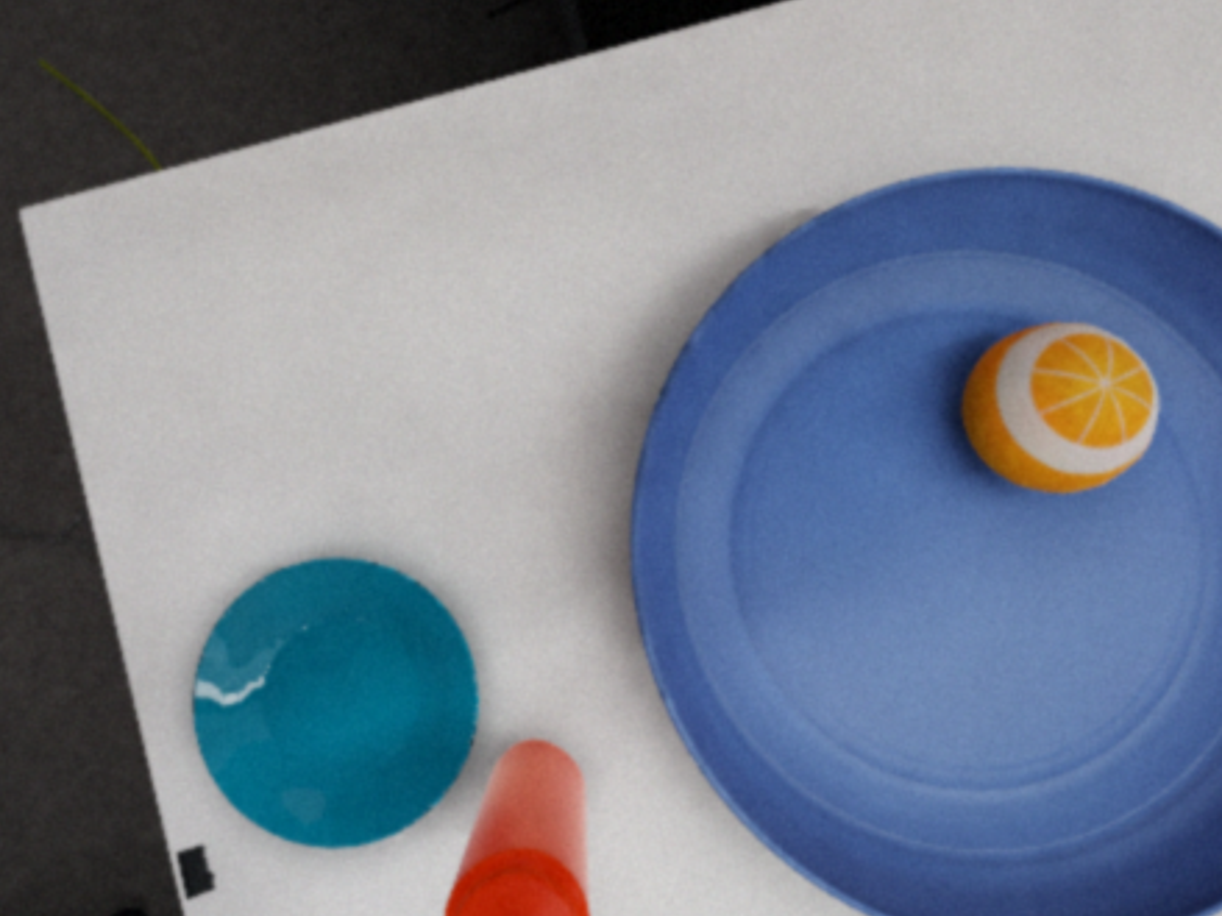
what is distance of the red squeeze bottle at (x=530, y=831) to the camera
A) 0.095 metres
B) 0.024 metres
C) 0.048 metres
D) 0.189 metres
D
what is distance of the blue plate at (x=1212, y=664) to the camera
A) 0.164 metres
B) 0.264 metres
B
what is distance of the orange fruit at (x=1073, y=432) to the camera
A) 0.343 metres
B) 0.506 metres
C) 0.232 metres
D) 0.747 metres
C
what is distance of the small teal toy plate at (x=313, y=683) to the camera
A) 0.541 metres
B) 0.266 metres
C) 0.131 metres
B
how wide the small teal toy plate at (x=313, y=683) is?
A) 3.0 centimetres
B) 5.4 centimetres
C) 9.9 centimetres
C
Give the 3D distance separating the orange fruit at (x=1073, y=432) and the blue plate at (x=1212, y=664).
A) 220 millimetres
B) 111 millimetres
B
